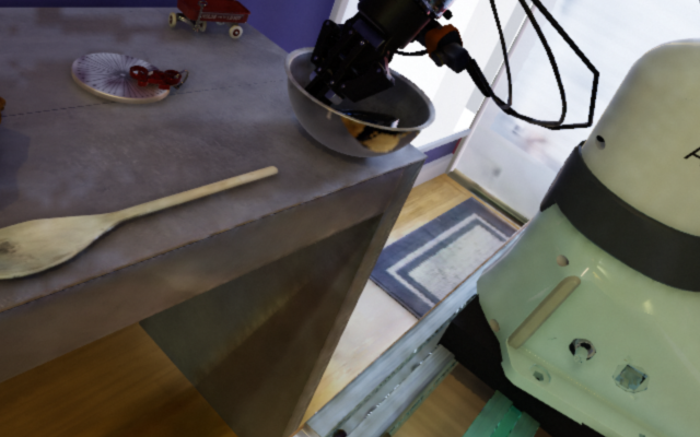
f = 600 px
<question>If I'm looking through this camera, how far away is the red key chain at column 168, row 81 (inches)? No need to be exact.</question>
<answer>28 in</answer>
<question>Which is the more distant of the white round disc at column 105, row 72 and the red toy wagon at column 191, row 12?</question>
<answer>the red toy wagon</answer>
<question>Please tell me the depth of the surface at column 607, row 321 as seen from the camera. (Unit: inches) No need to be exact.</question>
<answer>15 in</answer>
<question>am i right that the surface at column 71, row 127 is further from camera than the long handled utensil at column 10, row 250
(Y/N)</question>
<answer>Y</answer>
<question>Is the surface at column 287, row 96 nearer to the camera than the surface at column 477, row 213, or the other way round?</question>
<answer>the surface at column 287, row 96</answer>
<question>From where this photo was taken, how far away is the surface at column 316, row 156 (inches)? No need to be exact.</question>
<answer>29 in</answer>
<question>depth from camera for the surface at column 190, row 318
(Unit: inches) No need to be exact.</question>
<answer>49 in</answer>
